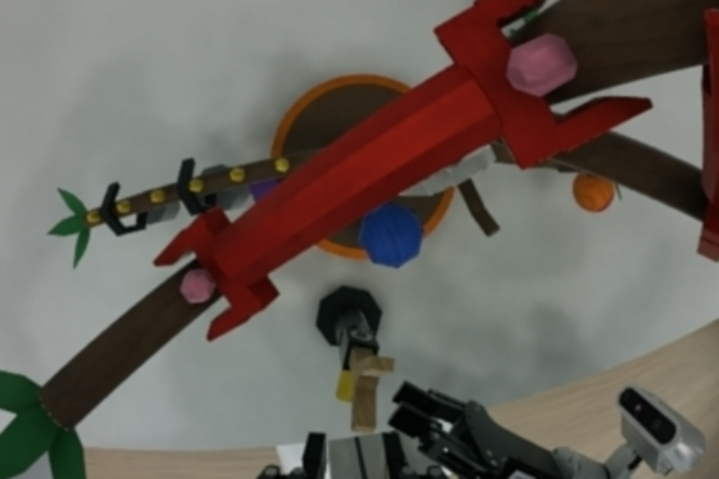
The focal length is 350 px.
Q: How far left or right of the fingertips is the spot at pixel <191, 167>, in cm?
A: For the spot at pixel <191, 167>: 7.4 cm left.
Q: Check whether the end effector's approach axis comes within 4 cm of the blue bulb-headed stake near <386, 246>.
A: no
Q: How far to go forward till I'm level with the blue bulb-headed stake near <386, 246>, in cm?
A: About 4.9 cm.
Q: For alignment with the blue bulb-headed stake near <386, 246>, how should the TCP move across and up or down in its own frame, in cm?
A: Move the gripper 1.6 cm right and 8.6 cm up.
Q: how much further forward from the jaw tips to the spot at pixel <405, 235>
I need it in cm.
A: I'd say 4.9 cm.
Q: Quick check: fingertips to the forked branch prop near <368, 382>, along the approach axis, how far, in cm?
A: About 4.7 cm along the axis.
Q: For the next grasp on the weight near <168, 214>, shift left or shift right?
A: Easy: left.
